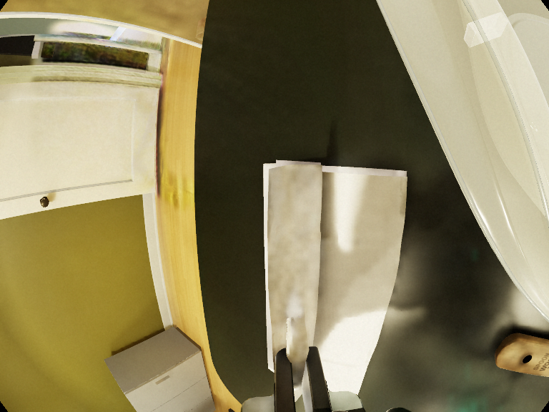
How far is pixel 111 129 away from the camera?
4.300 feet

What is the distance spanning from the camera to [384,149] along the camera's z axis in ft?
0.319

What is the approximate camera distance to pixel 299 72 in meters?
0.115

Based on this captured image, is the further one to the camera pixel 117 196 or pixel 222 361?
pixel 117 196

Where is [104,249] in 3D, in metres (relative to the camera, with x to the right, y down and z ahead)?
(-1.314, 0.339, 1.432)

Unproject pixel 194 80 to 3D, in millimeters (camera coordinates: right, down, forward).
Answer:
(-510, -796, 1264)

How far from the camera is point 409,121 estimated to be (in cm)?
8.8

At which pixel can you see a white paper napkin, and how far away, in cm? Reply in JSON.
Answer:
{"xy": [314, 210], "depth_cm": 10.8}

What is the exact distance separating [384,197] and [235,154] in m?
0.098

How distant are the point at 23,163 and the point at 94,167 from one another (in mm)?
536

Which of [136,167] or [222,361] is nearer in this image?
[222,361]

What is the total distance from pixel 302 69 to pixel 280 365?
0.482 feet

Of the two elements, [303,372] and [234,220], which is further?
[234,220]

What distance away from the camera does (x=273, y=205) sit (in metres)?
0.079

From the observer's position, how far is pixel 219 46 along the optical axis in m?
0.146

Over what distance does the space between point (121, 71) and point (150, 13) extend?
1.032 metres

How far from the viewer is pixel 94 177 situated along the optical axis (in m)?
1.268

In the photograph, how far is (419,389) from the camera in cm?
9.4
